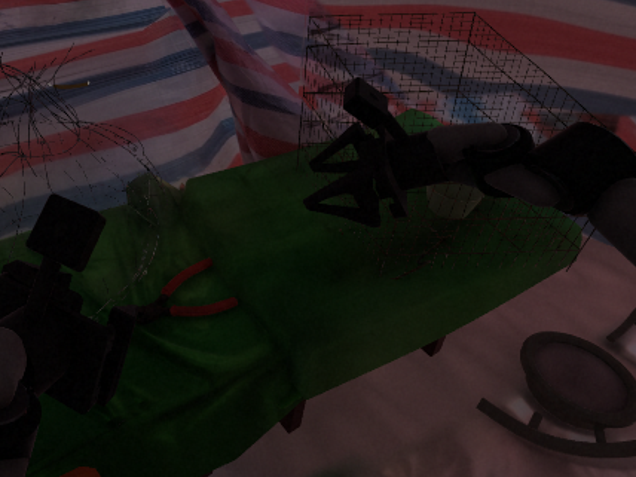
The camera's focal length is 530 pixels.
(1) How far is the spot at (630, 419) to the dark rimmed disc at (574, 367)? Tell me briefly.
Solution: The distance from the spot at (630, 419) to the dark rimmed disc at (574, 367) is 11.9 centimeters.
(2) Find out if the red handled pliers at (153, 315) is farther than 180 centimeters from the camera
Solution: No.
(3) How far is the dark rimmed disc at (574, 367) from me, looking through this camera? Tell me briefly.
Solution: The z-distance from the camera to the dark rimmed disc at (574, 367) is 144.7 centimeters.
